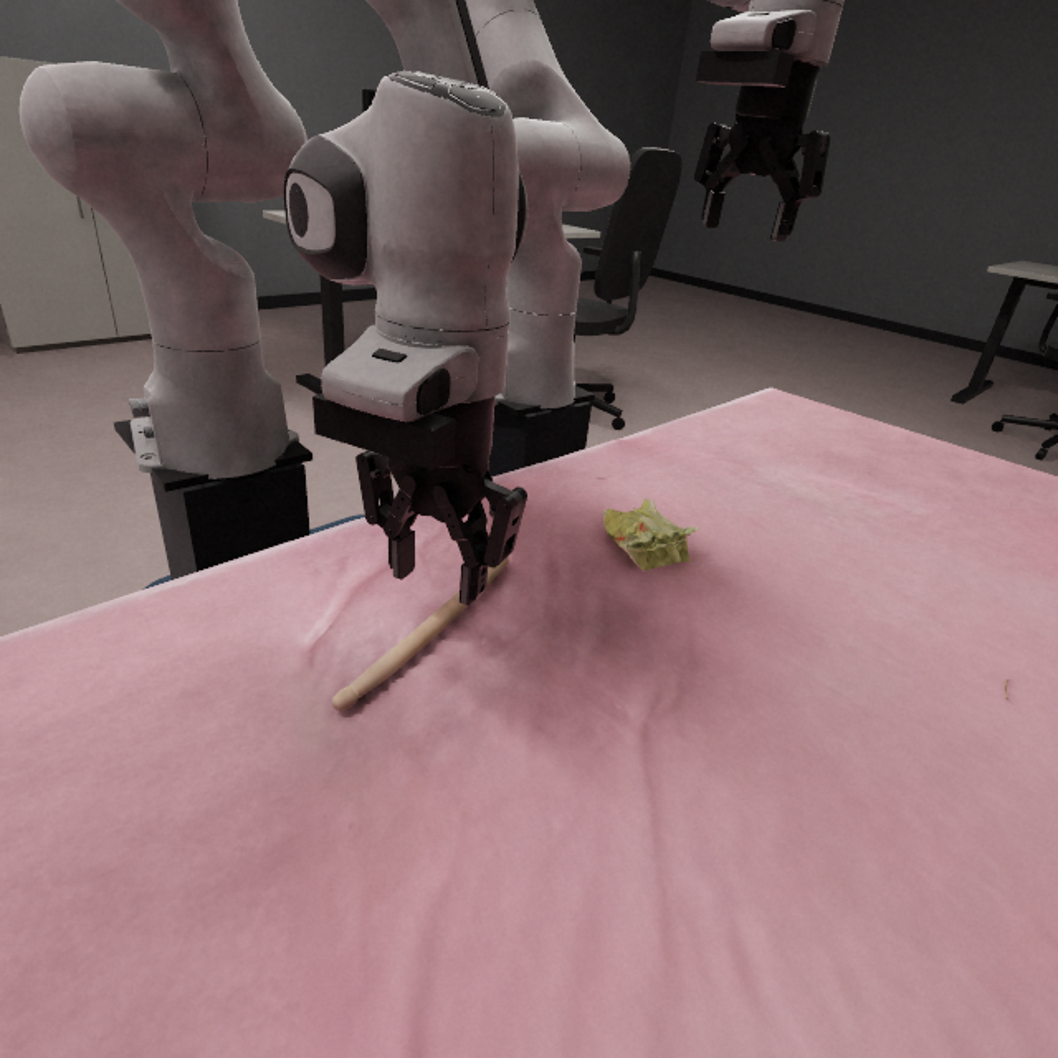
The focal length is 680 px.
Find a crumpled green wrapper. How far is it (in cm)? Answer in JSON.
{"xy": [640, 531], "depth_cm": 70.2}
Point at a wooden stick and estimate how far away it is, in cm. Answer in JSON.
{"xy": [395, 658], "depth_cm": 52.0}
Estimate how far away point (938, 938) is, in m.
0.381
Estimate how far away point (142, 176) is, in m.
0.611
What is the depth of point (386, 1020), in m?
0.321
